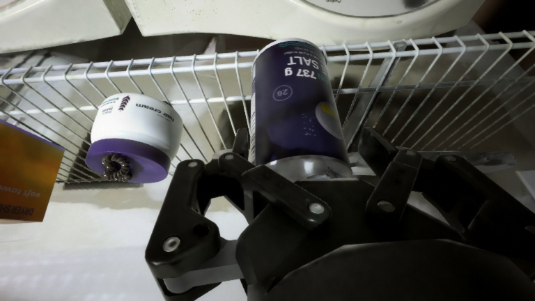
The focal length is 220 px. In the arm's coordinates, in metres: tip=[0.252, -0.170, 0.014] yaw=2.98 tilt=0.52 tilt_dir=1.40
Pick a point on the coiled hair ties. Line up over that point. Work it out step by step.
Coiled hair ties: at (107, 173)
Going straight down, the gripper lands at: (291, 50)
Offset right in the picture: about -0.208 m
Offset up in the picture: about -0.089 m
Picture right, in the arm's axes = (cos(yaw), sin(yaw)) = (cos(2.98), sin(2.98)) = (-0.987, 0.161)
Picture up, in the arm's axes = (-sin(yaw), cos(yaw)) = (-0.161, -0.987)
Move = offset right * picture right + offset up * picture up = -0.208 * (-0.987, 0.161) + (-0.089) * (-0.161, -0.987) = (0.220, 0.054) m
Target = tip + move = (0.252, -0.170) + (0.220, 0.054) = (0.472, -0.116) m
Length of the move = sqrt(0.220^2 + 0.054^2) = 0.227 m
Lined up already (within 0.02 m)? 0.227 >= 0.02, so no
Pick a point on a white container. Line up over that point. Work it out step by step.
White container: at (137, 123)
Going straight down, the gripper lands at: (291, 50)
Offset right in the picture: about -0.174 m
Offset up in the picture: about -0.061 m
Picture right, in the arm's axes = (cos(yaw), sin(yaw)) = (cos(2.98), sin(2.98)) = (-0.987, 0.161)
Picture up, in the arm's axes = (-sin(yaw), cos(yaw)) = (-0.161, -0.987)
Move = offset right * picture right + offset up * picture up = -0.174 * (-0.987, 0.161) + (-0.061) * (-0.161, -0.987) = (0.182, 0.032) m
Target = tip + move = (0.252, -0.170) + (0.182, 0.032) = (0.434, -0.138) m
Length of the move = sqrt(0.182^2 + 0.032^2) = 0.185 m
Lined up already (within 0.02 m)? 0.185 >= 0.02, so no
